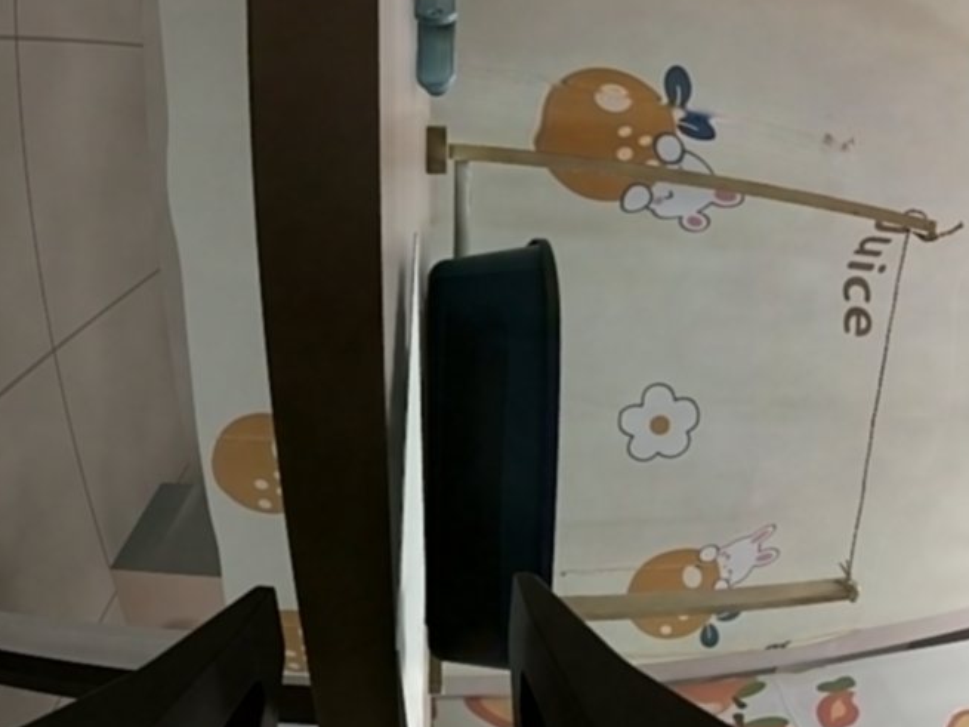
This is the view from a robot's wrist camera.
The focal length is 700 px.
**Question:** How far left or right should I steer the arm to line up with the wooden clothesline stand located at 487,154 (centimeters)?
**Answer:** Right: 4.2 cm.

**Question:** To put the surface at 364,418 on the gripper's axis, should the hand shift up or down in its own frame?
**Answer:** Up.

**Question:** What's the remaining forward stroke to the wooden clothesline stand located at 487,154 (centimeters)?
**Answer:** About 43.5 cm.

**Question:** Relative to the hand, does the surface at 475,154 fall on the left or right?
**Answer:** Right.

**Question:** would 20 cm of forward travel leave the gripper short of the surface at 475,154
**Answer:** Yes.

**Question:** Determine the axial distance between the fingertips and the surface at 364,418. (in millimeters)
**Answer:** About 16 mm.

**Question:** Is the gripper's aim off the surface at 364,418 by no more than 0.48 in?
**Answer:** No.

